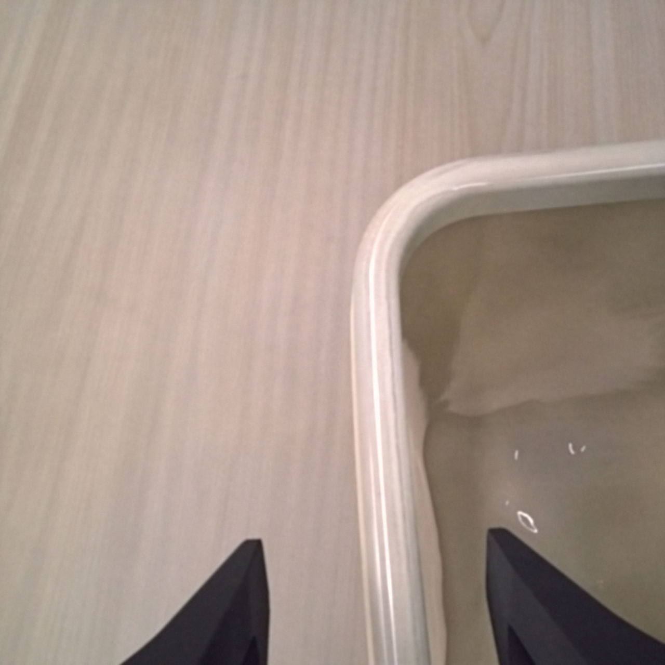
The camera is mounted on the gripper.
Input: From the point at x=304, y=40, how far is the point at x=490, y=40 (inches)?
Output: It's about 3.7 inches.
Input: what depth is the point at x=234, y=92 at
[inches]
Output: Maybe 12.9 inches.
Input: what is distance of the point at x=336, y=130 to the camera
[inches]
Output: Roughly 12.4 inches.
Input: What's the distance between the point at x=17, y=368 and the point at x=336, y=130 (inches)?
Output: Straight line: 7.0 inches.
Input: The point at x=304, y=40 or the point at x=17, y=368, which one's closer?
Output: Going with the point at x=17, y=368.
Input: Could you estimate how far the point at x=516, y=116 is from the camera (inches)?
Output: Approximately 12.4 inches.
